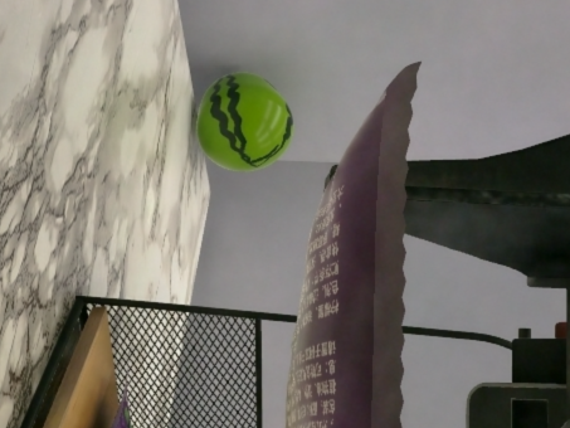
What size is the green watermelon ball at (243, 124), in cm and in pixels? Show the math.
Real size ≈ 8.2 cm
Edge pixels: (207, 88), (277, 158)
Size in the image = sqrt((277 - 207)^2 + (158 - 88)^2) = 99 px
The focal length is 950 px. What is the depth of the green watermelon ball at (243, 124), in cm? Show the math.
Distance = focal length * real size / size in the image = 950 * 8.2 / 99 = 78.7 cm
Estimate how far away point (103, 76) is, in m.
0.527
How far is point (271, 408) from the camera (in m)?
0.776
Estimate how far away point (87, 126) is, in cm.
50.3
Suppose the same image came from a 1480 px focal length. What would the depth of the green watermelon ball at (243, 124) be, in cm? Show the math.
Distance = focal length * real size / size in the image = 1480 * 8.2 / 99 = 122.6 cm
